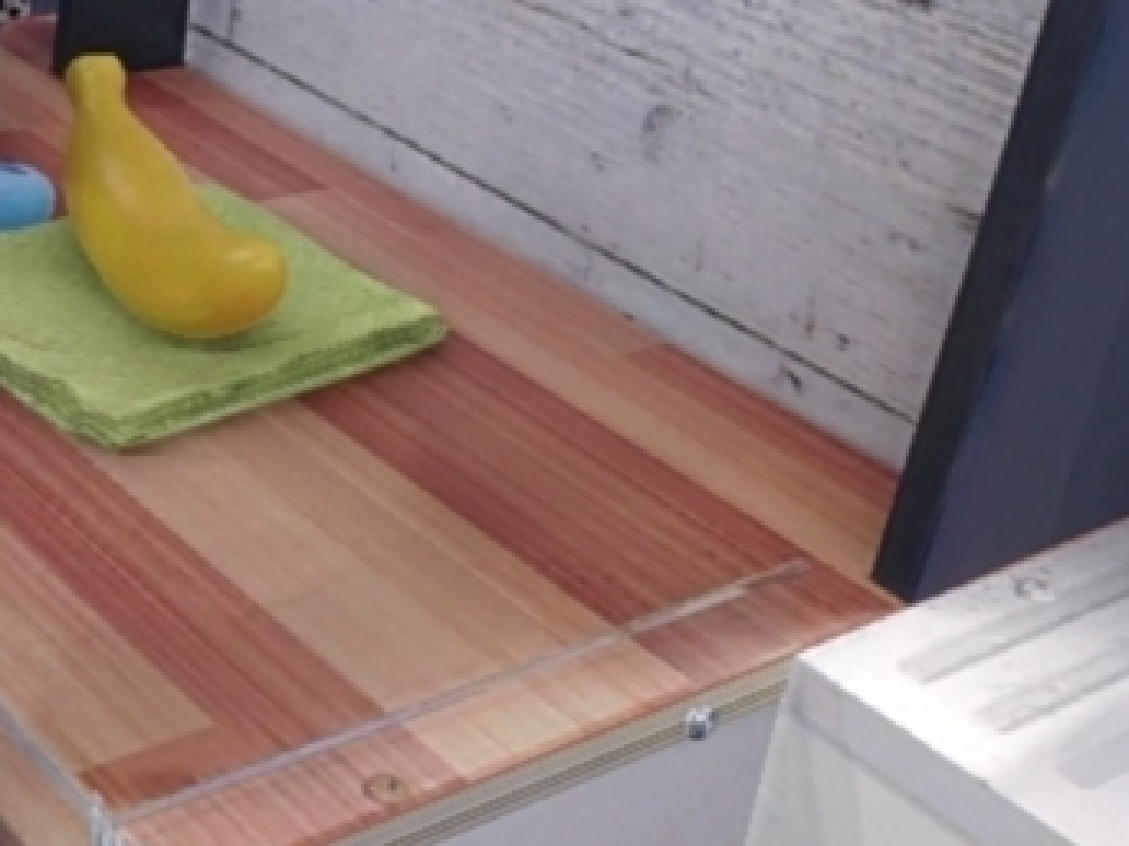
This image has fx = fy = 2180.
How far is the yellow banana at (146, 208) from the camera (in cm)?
52.8
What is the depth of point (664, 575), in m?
0.451
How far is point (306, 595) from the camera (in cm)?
43.0
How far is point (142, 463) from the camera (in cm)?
47.1
